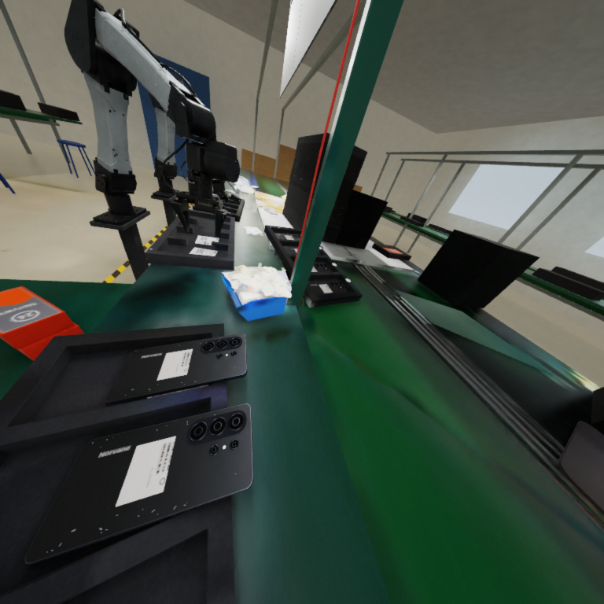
From the camera's point of view, which is nearer: the phone at (150,472) or the red box at (40,330)?
the phone
The blue bin at (278,306) and the point at (212,444): which of them is farther from the lens?
the blue bin at (278,306)
How far from the camera would you say the wipes at (256,280) is? [centimetres]
42.8cm
